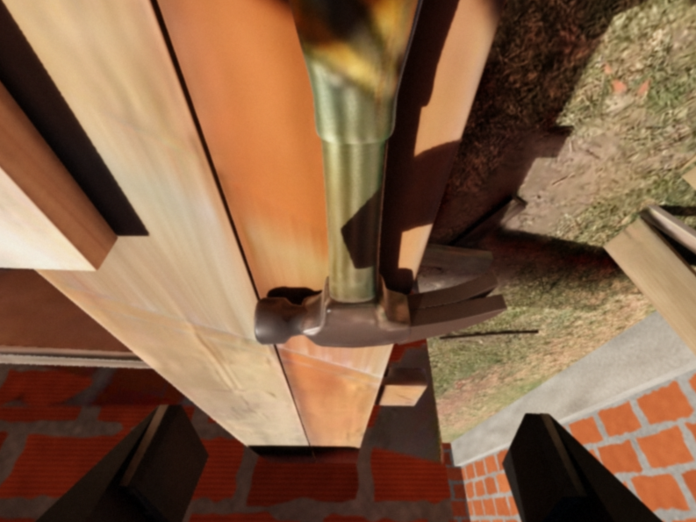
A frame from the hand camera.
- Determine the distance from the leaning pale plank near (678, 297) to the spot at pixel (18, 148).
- approximately 1.454 m
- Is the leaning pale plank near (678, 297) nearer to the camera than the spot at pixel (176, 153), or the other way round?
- the spot at pixel (176, 153)
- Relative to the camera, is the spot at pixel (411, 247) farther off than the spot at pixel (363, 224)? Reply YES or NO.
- YES
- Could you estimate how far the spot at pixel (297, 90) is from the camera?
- approximately 0.109 m
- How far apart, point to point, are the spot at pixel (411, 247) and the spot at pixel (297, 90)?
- approximately 0.091 m
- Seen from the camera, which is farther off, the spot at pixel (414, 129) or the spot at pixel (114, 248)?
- the spot at pixel (114, 248)
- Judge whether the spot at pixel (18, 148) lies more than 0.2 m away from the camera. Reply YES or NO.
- NO
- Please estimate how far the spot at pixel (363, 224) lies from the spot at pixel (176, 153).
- approximately 0.078 m
